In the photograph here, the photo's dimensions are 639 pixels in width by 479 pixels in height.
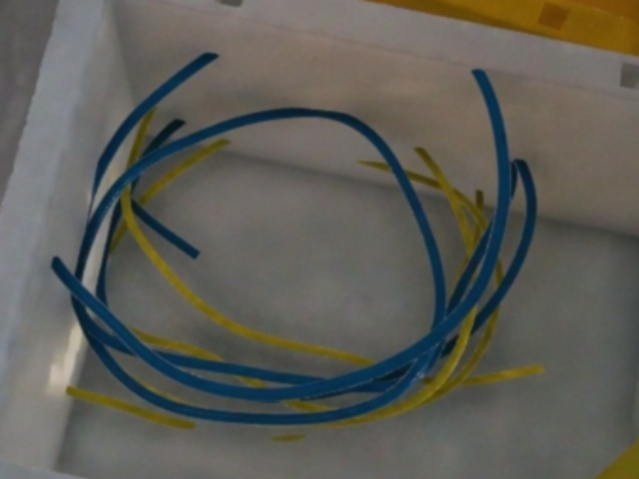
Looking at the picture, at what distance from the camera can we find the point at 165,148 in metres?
0.287

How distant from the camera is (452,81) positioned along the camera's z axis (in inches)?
10.52

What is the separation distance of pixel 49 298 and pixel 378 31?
90mm

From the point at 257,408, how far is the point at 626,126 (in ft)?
0.379

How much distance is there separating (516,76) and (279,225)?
90mm

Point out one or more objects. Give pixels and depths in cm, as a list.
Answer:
- blue cable [391,382]: 28.0 cm
- yellow cable [397,409]: 28.6 cm

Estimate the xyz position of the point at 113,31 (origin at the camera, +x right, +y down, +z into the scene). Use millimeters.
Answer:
(-46, -46, 269)

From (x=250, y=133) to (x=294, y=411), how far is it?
0.073 meters

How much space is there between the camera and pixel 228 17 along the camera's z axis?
0.259 m

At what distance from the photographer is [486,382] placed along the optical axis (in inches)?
12.11

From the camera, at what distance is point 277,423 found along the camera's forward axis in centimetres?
27.1

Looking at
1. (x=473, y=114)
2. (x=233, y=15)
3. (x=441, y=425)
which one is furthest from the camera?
(x=441, y=425)

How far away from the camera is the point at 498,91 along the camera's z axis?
26.8 cm

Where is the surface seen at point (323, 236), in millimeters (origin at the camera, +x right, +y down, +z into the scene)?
(1, -1, 326)

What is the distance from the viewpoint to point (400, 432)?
31.3 cm

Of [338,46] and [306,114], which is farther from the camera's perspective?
[306,114]

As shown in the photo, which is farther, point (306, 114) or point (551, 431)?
point (551, 431)

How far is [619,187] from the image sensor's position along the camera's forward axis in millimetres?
305
